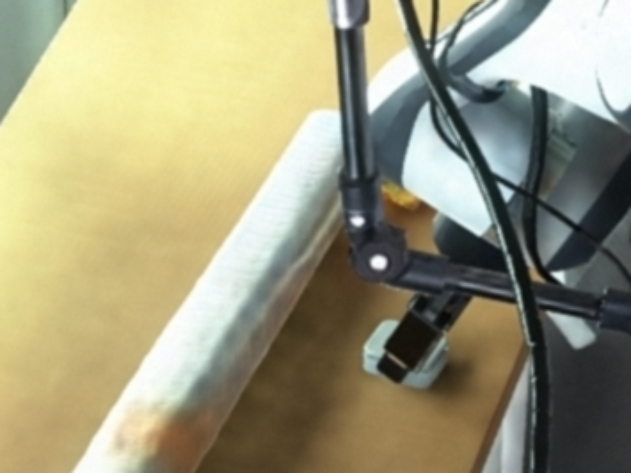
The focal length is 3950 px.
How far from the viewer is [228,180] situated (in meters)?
3.063

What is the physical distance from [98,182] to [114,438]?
41.0 centimetres

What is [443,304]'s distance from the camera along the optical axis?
2766 millimetres

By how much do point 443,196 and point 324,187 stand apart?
377 mm

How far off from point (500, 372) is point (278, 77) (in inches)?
15.99

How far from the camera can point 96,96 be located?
3.151 meters

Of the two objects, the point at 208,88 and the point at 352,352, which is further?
the point at 208,88

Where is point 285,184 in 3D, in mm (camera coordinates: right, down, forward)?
(-23, -39, 2958)

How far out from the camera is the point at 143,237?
3.004m

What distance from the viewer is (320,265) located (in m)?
2.977

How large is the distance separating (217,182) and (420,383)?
0.958 feet

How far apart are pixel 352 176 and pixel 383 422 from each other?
0.513m

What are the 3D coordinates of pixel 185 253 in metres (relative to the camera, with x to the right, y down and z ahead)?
(-0.098, 0.013, 2.989)

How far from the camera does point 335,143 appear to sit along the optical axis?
3001mm

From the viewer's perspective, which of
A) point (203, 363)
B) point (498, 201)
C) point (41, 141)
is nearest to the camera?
point (498, 201)

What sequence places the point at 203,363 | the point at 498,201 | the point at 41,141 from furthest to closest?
the point at 41,141, the point at 203,363, the point at 498,201

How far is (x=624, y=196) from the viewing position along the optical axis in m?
2.598

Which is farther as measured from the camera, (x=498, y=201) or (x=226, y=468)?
(x=226, y=468)

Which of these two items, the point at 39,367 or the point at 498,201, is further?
the point at 39,367

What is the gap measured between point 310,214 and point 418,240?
0.111 metres

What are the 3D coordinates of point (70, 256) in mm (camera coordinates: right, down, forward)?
(-185, 16, 2984)

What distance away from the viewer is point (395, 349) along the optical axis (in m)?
2.790

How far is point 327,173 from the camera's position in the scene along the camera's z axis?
2.971 m
